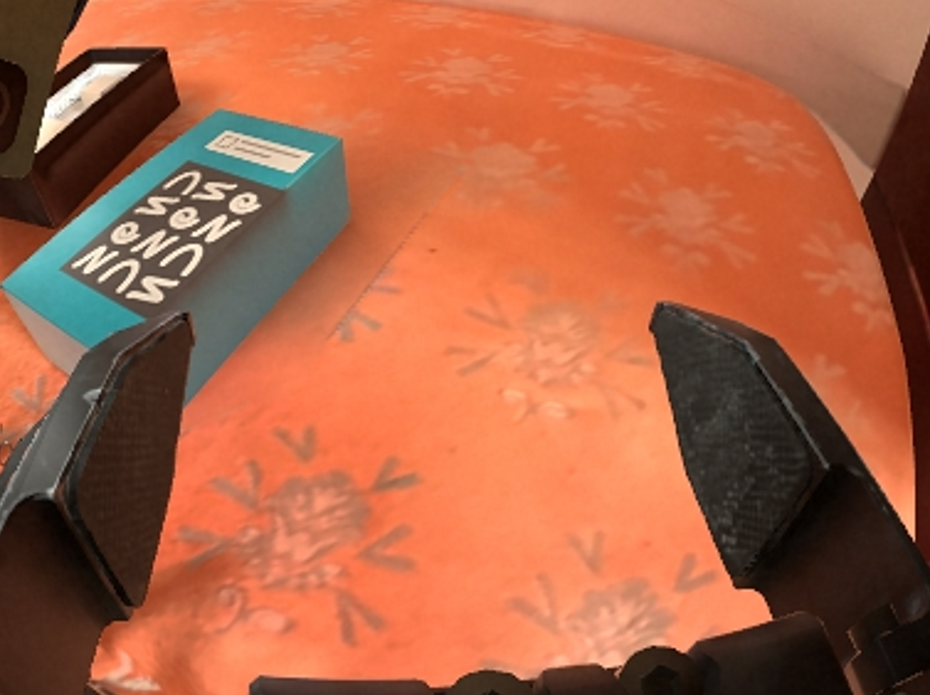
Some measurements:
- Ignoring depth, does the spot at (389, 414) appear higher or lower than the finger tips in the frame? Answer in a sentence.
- The spot at (389, 414) is lower in the frame.
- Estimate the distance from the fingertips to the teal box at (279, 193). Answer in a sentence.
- The gap is 21.8 cm.
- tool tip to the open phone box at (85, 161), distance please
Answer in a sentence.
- I'd put it at 40.0 cm.
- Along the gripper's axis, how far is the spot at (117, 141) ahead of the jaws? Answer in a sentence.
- The spot at (117, 141) is 35.4 cm ahead.
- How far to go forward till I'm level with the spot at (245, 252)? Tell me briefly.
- 17.2 cm from the fingertips.
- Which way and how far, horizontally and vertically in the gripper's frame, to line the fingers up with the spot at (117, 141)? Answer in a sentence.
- The in-plane displacement from the gripper axis to the spot at (117, 141) amounts to 21.5 cm to the left and 8.5 cm down.
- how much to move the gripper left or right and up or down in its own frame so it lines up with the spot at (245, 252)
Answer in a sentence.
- To center the spot at (245, 252) on the tool axis, the gripper moves 7.3 cm to the left and 8.6 cm down.
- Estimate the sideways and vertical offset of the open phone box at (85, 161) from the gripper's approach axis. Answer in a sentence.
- Move 22.8 cm to the left and 8.7 cm down.
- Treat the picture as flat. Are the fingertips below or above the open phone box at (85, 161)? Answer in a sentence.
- In the picture, the fingertips are below the open phone box at (85, 161).
